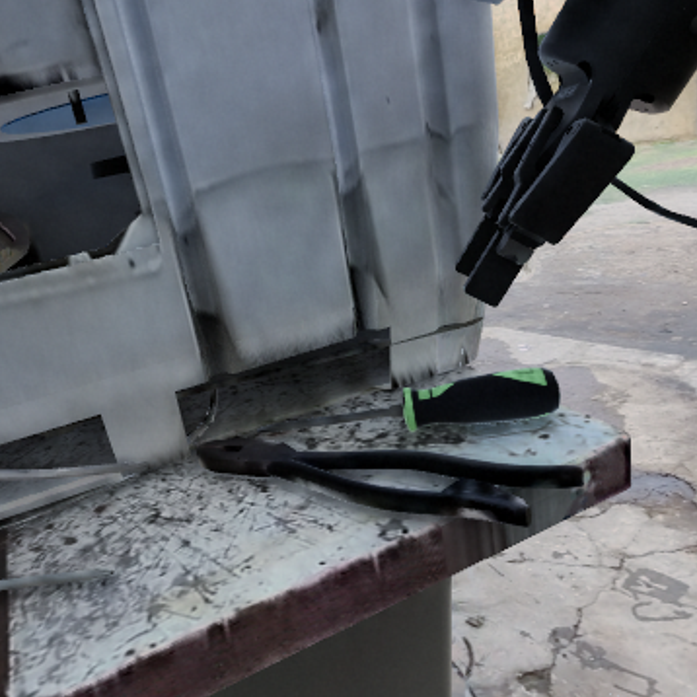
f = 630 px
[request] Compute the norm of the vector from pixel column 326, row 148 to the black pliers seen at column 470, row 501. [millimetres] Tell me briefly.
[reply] Approximately 229 millimeters.
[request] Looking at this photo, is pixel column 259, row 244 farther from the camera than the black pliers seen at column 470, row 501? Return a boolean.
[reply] true
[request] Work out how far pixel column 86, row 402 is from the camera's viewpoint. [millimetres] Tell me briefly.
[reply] Somewhere near 386 millimeters.
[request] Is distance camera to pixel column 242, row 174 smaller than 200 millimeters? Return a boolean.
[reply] false
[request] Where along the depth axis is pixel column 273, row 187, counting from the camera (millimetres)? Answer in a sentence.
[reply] It's roughly 391 millimeters from the lens.
